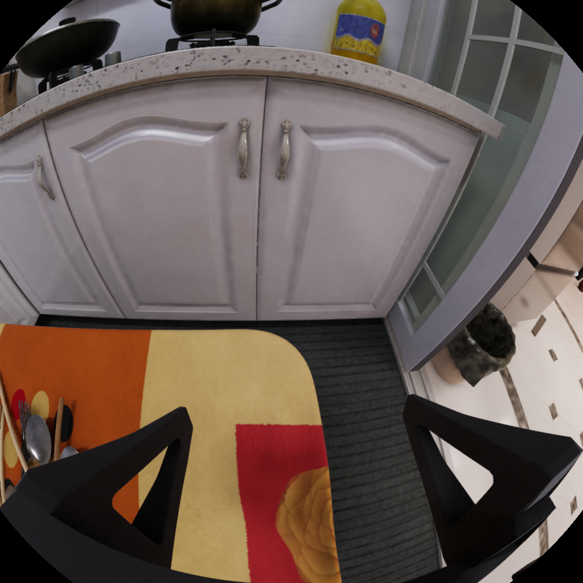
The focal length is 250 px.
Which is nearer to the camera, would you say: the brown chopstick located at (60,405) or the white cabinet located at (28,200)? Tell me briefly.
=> The brown chopstick is nearer the lens.
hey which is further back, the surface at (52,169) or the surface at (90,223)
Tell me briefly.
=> I'd go with the surface at (90,223).
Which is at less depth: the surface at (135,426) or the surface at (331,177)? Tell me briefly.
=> The surface at (135,426) is nearer the lens.
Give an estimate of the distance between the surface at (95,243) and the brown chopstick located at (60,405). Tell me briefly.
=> They're about 48.4 cm apart.
